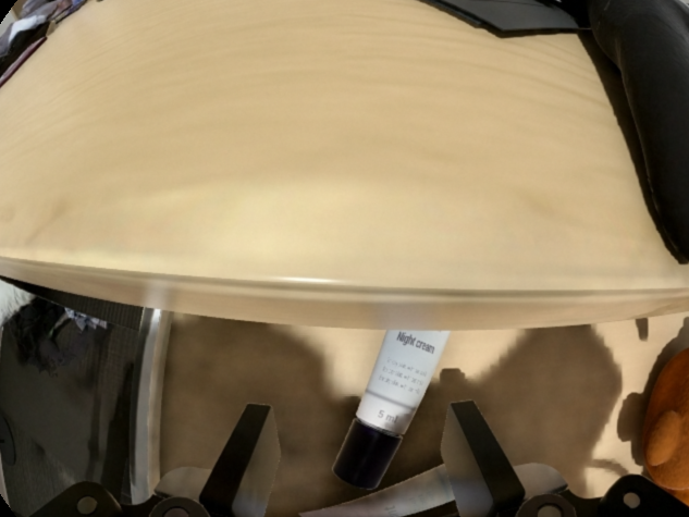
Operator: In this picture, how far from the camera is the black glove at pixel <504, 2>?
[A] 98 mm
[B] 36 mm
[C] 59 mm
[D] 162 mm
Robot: C
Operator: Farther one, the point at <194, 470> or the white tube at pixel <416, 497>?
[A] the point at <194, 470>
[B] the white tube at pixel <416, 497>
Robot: B
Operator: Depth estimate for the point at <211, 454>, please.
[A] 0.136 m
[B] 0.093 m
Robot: B
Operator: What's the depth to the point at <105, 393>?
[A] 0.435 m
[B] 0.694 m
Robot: B
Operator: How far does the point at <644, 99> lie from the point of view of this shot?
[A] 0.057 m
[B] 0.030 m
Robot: B
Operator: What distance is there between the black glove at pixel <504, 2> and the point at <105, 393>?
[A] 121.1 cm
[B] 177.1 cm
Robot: A
